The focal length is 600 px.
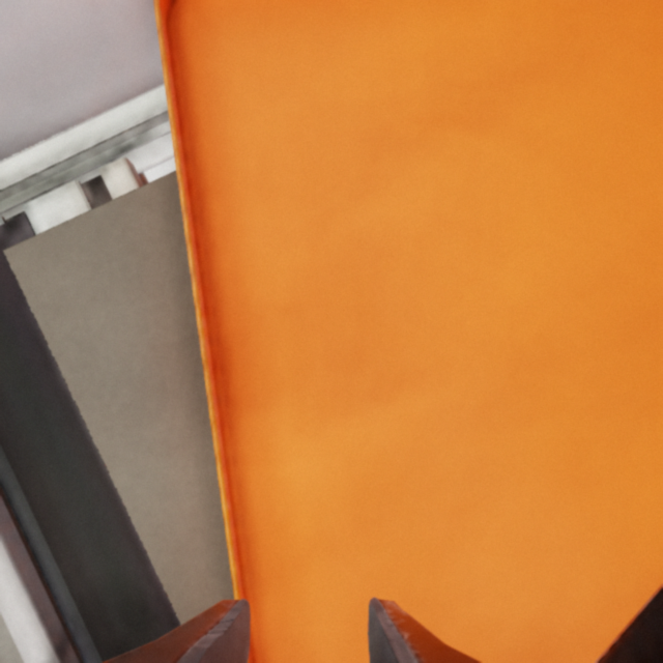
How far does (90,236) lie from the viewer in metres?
0.203

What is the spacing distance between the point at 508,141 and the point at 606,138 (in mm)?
34

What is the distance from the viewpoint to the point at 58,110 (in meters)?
0.249

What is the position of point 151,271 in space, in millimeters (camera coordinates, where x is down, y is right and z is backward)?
(-20, -61, -203)

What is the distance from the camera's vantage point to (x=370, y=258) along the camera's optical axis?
0.668ft

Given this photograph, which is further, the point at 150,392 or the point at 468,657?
the point at 150,392

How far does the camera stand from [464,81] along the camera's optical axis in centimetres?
20.7

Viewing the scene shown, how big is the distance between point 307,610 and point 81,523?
0.084 metres

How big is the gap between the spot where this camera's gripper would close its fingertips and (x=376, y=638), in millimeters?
19

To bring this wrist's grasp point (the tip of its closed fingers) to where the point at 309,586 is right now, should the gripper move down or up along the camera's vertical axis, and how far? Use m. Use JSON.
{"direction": "down", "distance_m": 0.030}

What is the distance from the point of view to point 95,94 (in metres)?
0.251

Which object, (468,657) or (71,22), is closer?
(468,657)

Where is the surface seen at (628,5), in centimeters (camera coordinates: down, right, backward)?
(-11.3, 10.3, -20.9)

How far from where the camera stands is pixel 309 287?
0.203 metres

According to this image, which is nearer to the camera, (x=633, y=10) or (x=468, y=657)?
(x=468, y=657)

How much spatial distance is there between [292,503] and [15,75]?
0.595 ft

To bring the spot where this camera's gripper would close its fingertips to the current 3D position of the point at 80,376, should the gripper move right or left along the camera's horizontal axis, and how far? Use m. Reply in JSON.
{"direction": "left", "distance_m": 0.079}

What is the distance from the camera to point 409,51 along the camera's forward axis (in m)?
0.207

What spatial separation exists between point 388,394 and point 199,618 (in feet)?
0.358

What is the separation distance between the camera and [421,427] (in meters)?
0.201

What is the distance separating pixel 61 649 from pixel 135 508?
0.053 meters

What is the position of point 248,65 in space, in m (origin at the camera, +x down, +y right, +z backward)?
(-0.091, -0.028, -0.206)

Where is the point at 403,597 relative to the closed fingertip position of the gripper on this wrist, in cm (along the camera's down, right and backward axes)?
(3.4, 2.8, -7.4)

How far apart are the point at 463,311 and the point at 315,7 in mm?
116

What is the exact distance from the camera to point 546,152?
0.206 metres
